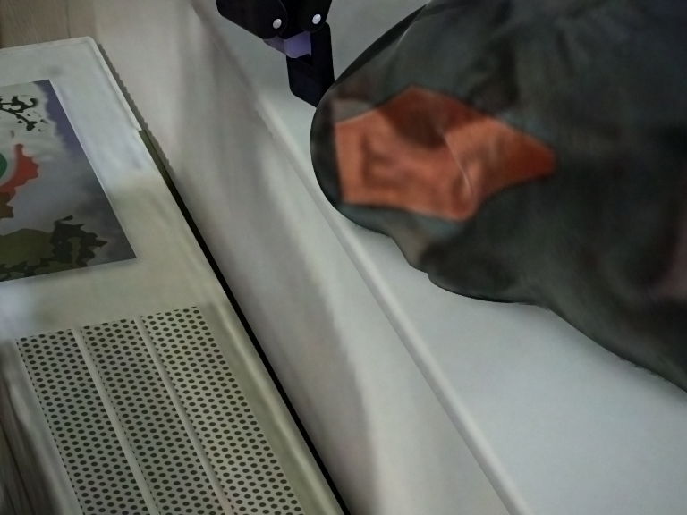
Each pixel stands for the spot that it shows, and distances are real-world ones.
How far is the point at [404, 24] from the point at [6, 65]? Straight line: 0.520 m.
The point at [491, 382] or the point at [6, 65], farther from camera? The point at [6, 65] is deeper.
Which one is less deep in the scene, the point at [182, 287] or the point at [404, 24]? The point at [404, 24], I think.
Is the point at [20, 69] located more distant from the camera compared to the point at [553, 262]? yes
How far back from the lens is the point at [266, 369]? 1.094 m from the camera.
